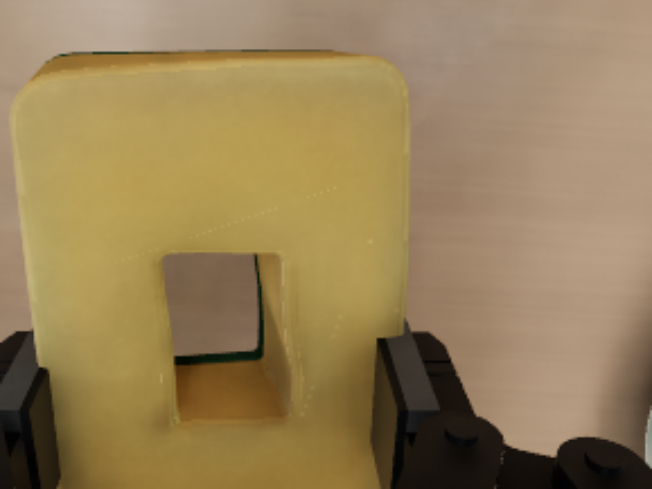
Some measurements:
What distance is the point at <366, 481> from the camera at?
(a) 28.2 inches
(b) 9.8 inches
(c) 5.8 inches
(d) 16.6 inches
(c)
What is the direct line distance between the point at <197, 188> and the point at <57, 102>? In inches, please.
1.0 inches
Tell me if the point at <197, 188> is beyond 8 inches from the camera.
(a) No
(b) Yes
(a)
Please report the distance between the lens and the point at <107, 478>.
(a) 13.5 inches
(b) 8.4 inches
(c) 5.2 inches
(c)
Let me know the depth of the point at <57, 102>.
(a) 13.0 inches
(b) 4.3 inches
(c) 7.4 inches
(b)
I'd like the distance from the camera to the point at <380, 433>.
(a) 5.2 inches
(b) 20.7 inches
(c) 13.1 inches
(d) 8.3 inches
(a)
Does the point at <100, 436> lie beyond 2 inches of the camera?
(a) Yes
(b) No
(a)
